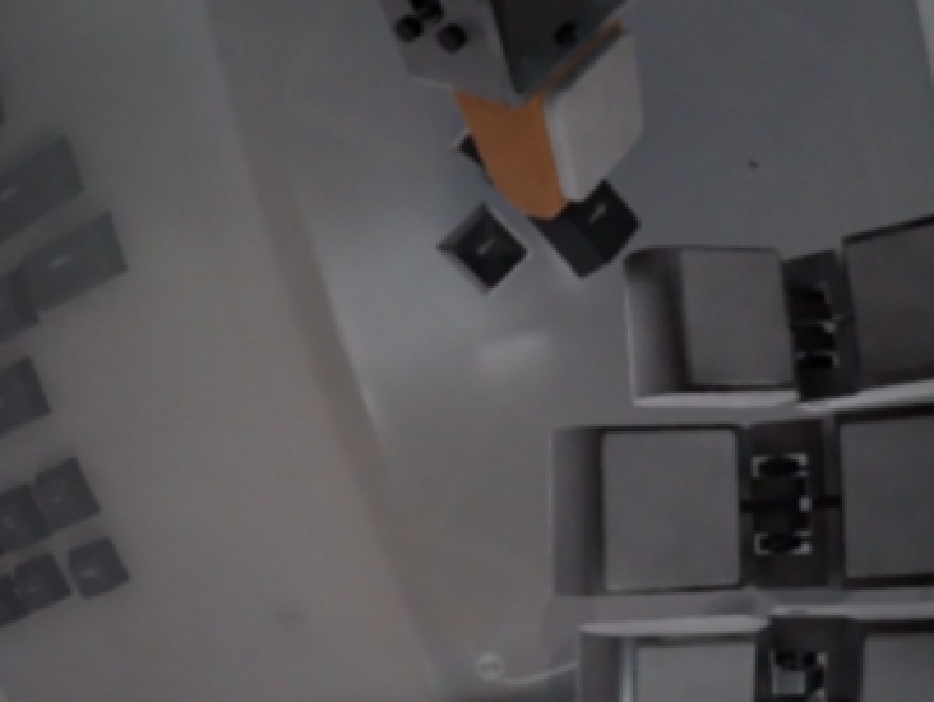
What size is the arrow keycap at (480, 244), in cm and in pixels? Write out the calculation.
Physical size ≈ 1.8 cm
Endpoints: (459, 223), (510, 274)
Apparent size = sqrt((510 - 459)^2 + (274 - 223)^2) = 72 px
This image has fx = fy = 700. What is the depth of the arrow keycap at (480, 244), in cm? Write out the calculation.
Depth = focal length * physical size / apparent size = 700 * 1.8 / 72 = 17.5 cm
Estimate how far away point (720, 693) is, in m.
0.102
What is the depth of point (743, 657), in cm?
10.3
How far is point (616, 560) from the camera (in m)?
0.110
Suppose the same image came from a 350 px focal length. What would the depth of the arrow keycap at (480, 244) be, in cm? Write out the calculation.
Depth = focal length * physical size / apparent size = 350 * 1.8 / 72 = 8.8 cm
